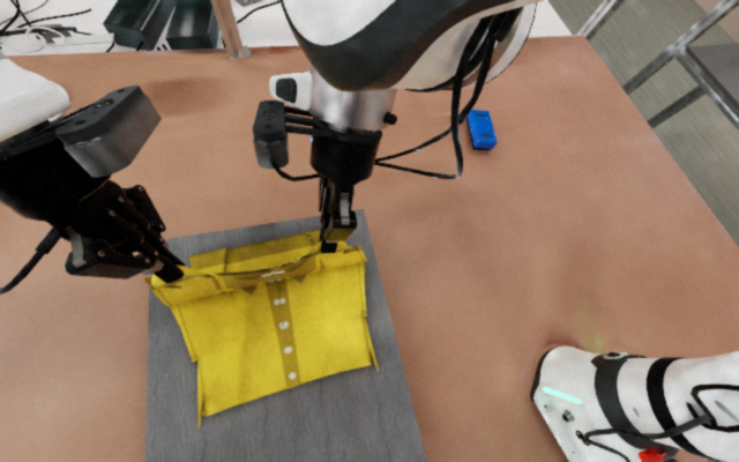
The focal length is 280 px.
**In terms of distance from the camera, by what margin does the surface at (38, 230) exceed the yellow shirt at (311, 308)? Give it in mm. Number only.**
79

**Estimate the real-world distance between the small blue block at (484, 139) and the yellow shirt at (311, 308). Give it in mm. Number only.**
593

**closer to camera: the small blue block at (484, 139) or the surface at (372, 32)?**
surface at (372, 32)

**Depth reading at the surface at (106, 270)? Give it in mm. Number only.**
253

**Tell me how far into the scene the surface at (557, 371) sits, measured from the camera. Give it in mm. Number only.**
521

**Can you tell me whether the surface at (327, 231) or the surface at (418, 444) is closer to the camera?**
surface at (327, 231)

